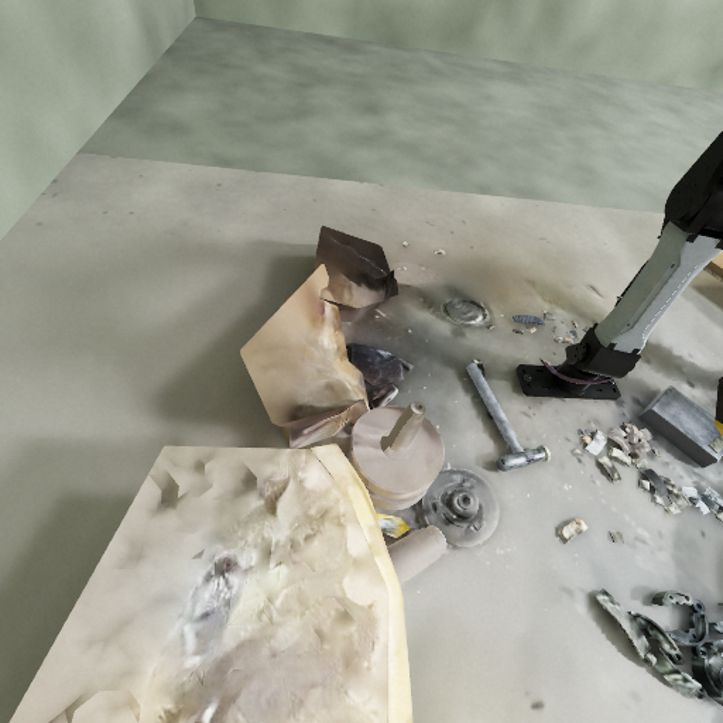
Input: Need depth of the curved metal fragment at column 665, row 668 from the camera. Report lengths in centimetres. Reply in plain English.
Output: About 49.2 centimeters.
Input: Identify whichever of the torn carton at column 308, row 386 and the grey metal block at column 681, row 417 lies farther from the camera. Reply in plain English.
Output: Probably the grey metal block.
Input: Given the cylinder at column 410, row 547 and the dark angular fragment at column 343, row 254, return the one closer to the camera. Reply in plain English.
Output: the cylinder
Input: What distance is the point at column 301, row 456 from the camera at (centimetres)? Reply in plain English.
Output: Roughly 46.5 centimeters from the viewpoint.
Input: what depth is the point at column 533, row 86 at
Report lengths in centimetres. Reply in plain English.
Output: Around 185.9 centimeters.
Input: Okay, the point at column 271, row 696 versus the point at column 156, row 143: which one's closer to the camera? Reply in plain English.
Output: The point at column 271, row 696, it seems.
